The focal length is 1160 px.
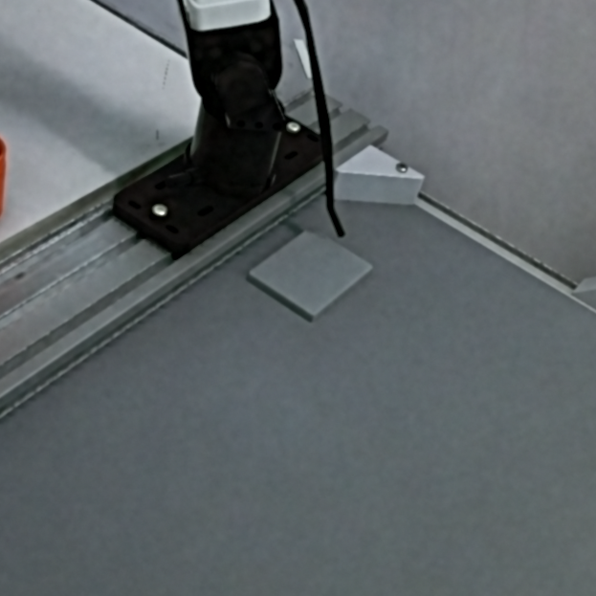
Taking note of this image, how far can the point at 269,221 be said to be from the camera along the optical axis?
2.967 ft

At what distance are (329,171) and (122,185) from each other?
0.540ft

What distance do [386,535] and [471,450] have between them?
0.103 metres

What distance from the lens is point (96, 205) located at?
0.883 meters

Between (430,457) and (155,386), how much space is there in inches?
7.42

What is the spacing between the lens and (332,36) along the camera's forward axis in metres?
0.994

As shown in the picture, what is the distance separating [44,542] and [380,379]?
10.68 inches

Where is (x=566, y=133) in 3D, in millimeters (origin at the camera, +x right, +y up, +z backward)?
(207, 127, -909)

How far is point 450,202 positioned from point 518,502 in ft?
1.065

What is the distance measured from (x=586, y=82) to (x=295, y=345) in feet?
0.979

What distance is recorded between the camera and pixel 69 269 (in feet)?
2.564

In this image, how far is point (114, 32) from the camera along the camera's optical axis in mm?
1041

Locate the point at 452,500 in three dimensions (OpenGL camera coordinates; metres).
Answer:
(0.099, -0.130, -0.748)

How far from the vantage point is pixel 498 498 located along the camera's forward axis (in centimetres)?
75.8

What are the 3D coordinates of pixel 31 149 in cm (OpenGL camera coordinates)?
(-20.5, 11.4, -88.8)

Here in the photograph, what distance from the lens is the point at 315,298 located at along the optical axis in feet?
2.791

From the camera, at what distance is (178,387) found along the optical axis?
0.765 metres

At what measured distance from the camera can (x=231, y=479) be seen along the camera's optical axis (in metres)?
0.719
